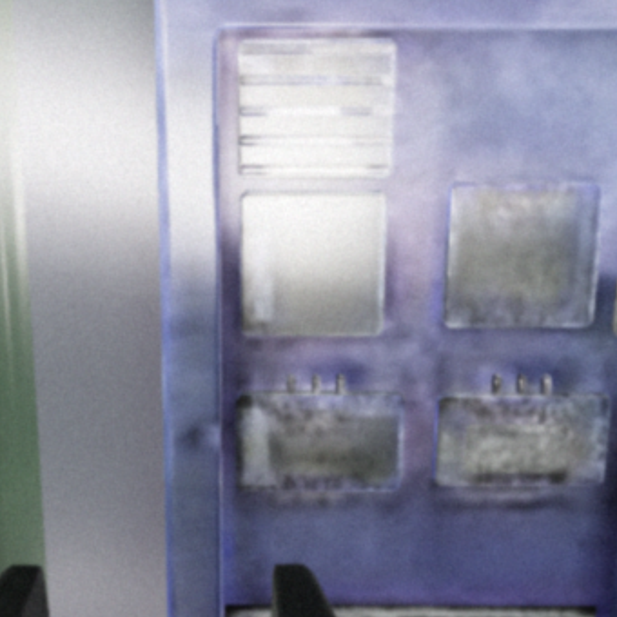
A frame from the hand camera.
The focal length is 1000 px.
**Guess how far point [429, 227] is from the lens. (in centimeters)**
10.0

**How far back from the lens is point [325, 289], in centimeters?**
10.0

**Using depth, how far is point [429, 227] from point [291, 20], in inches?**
1.0

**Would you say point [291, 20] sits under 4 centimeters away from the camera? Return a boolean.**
false

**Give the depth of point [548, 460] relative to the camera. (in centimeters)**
10.8

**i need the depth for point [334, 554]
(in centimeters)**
11.1

